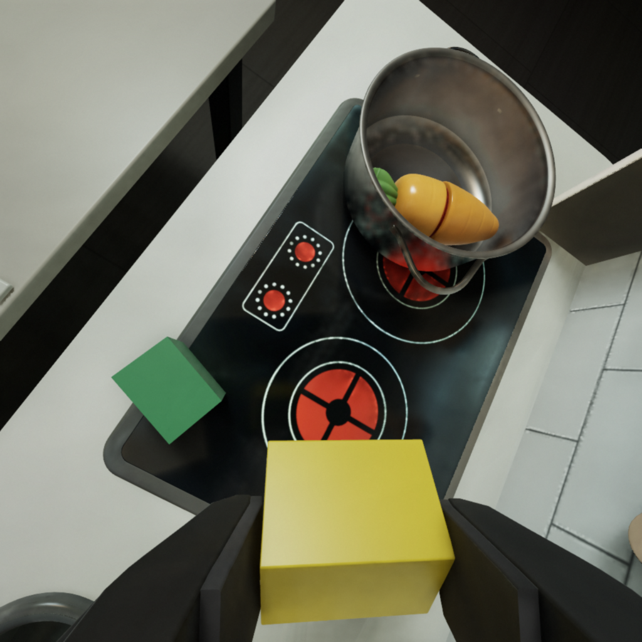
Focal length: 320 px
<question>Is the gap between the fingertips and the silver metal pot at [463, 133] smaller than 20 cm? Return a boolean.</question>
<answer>false</answer>
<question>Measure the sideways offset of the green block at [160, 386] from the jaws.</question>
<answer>7.5 cm to the left</answer>
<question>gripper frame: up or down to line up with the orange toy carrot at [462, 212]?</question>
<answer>up</answer>
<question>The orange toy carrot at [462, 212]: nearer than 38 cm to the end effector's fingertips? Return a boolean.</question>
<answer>true</answer>
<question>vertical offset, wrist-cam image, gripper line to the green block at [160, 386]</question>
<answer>3.4 cm up</answer>
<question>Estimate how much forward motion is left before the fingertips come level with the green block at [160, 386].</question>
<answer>5.3 cm</answer>
